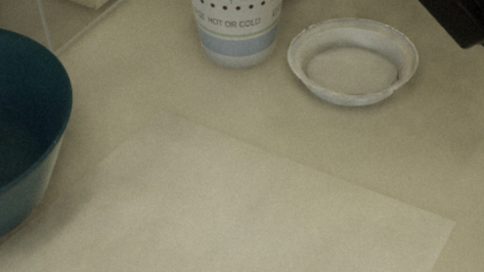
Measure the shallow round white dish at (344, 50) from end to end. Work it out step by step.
Physical size ≈ 9.4 cm
Edges: (288, 61), (418, 61)
Size in the image = 418 − 288 = 130 px
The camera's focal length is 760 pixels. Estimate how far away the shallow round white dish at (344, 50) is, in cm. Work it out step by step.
Depth = focal length × physical size / size in the image = 760 × 9.4 / 130 = 55.0 cm
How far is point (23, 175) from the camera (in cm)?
41.1
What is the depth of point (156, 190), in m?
0.491
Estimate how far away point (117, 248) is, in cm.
46.2
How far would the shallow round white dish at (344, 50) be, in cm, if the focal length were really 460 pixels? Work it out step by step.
Depth = focal length × physical size / size in the image = 460 × 9.4 / 130 = 33.3 cm
